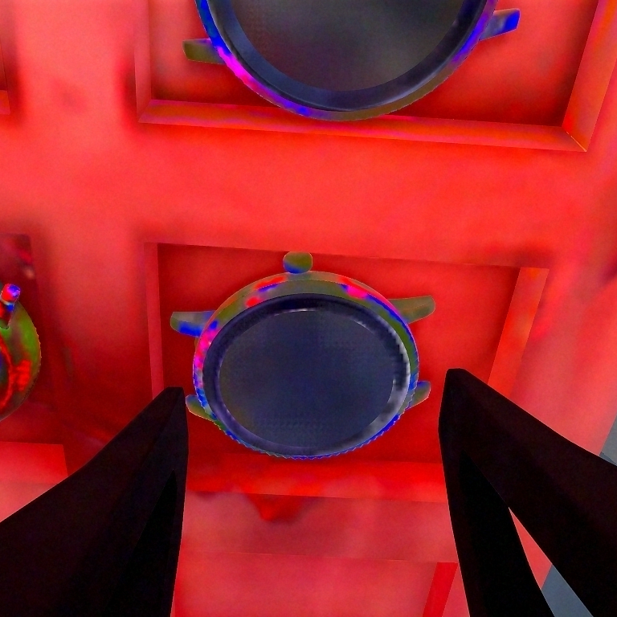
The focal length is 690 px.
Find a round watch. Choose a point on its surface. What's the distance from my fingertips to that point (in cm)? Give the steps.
Where the fingertips would meet: pixel (314, 405), depth ~ 12.3 cm
Round watch: pixel (294, 401), depth ~ 13.3 cm
Ahead = object depth - fingertip depth = 13.3 - 12.3 = 1.0 cm
Right of the fingertips ~ -0.3 cm
Down from the fingertips ~ 0.0 cm
Straight-line distance = sqrt(ahead**2 + right**2 + down**2) = sqrt(1.0**2 + (-0.3)**2 + 0.0**2) = 1.0 cm
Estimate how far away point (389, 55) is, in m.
0.098
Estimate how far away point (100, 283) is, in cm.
11.8
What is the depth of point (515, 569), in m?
0.103
